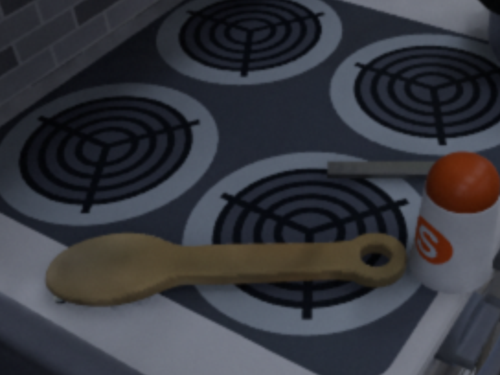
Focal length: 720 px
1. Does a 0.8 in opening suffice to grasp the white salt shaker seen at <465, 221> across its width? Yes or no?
No.
